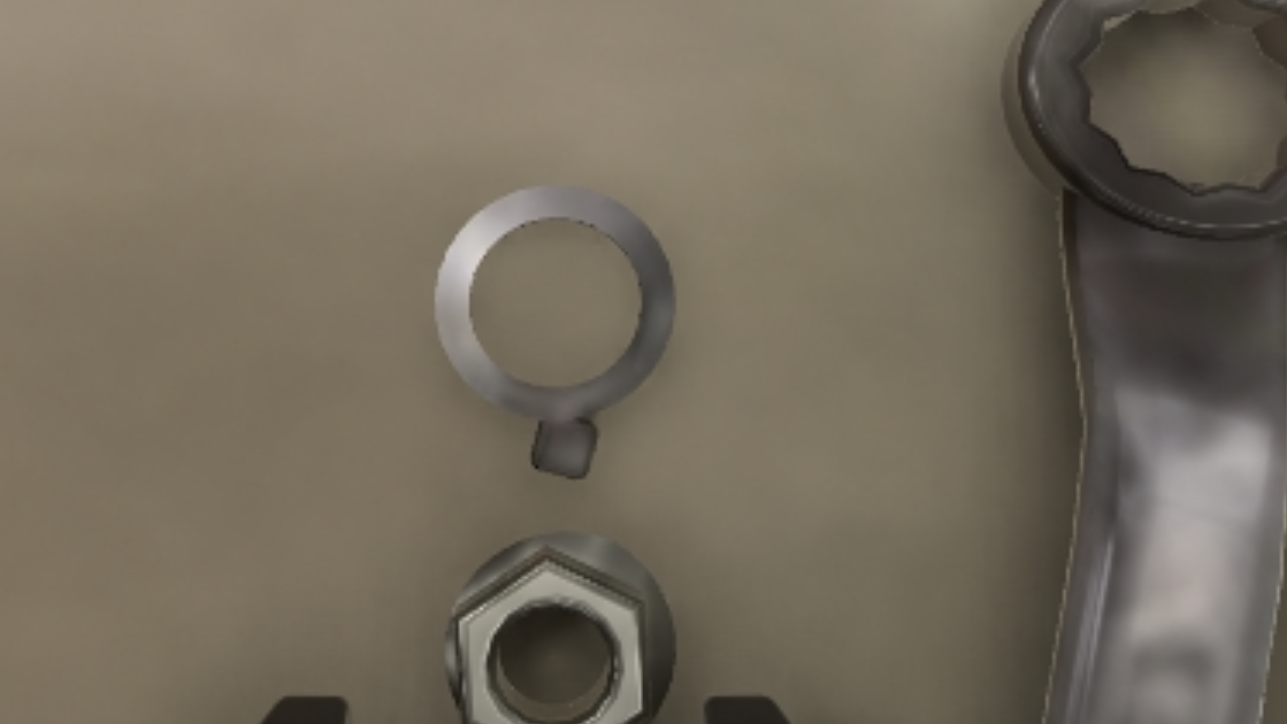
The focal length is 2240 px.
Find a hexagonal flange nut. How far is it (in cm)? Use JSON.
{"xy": [636, 674], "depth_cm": 14.1}
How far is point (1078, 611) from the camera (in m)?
0.13
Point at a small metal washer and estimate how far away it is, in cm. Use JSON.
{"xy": [564, 446], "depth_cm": 14.6}
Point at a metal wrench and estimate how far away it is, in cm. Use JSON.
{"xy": [1136, 260], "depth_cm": 14.1}
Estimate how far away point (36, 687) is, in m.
0.15
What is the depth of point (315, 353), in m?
0.15
